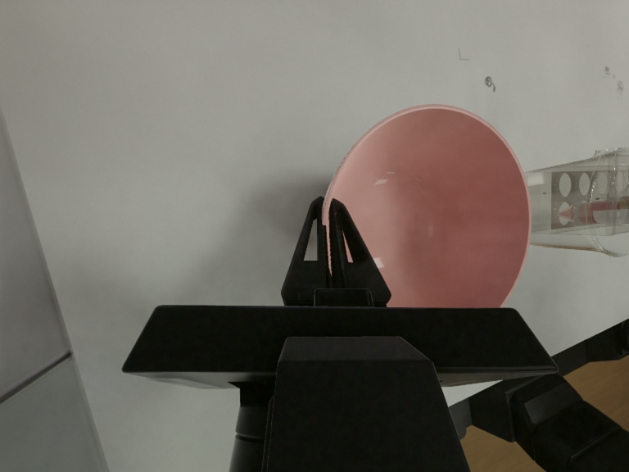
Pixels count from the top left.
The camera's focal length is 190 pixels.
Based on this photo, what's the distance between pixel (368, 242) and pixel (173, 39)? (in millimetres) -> 240 mm
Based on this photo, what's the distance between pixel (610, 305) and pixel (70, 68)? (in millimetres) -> 749 mm
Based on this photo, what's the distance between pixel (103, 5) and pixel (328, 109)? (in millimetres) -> 190 mm
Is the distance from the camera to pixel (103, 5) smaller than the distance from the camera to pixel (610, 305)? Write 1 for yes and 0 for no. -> 1
